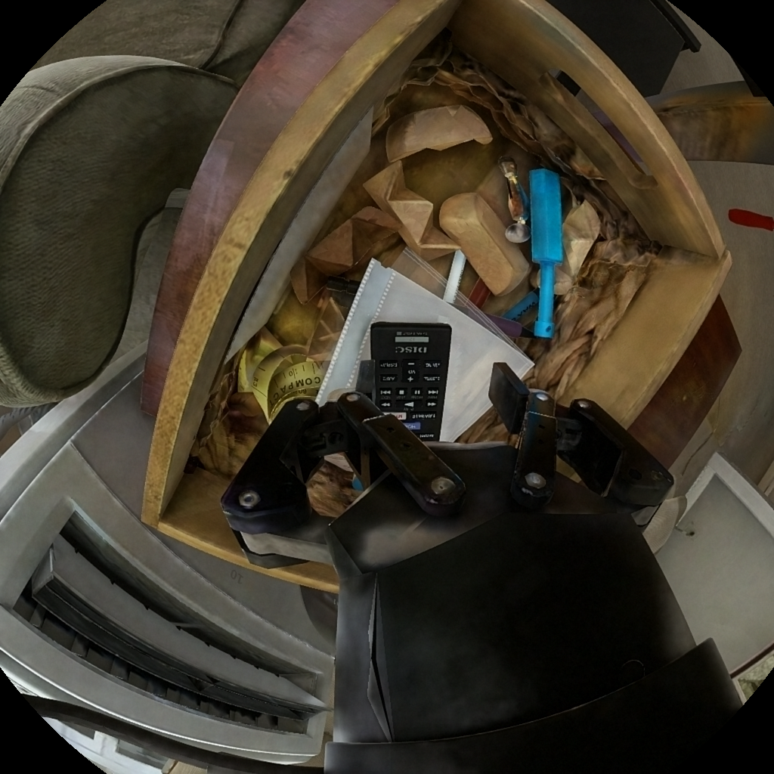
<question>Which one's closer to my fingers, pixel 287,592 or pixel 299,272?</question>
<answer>pixel 299,272</answer>
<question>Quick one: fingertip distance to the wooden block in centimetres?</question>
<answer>~9.3 centimeters</answer>
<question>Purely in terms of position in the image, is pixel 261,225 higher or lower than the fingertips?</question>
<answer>higher</answer>
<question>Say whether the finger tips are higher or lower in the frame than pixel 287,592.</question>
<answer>higher</answer>
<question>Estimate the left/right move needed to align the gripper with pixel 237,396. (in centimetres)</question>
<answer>left: 13.2 centimeters</answer>
